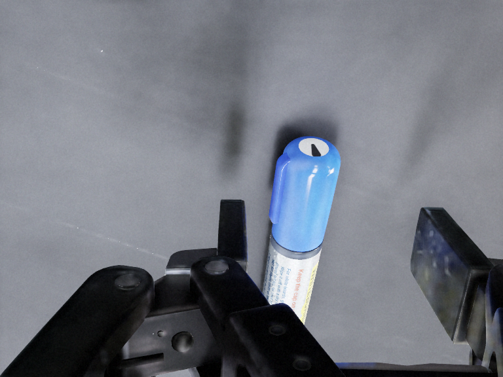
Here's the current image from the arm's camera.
<question>left/right distance from the fingertips to point (369, 42)
(in cm)</question>
<answer>right by 1.0cm</answer>
<question>wrist cam says up or down from the gripper axis for point (402, 157)?</question>
<answer>up</answer>
<question>Teleop question: on the wrist feed, do I drive up or down to aim at point (369, 42)?</question>
<answer>up</answer>
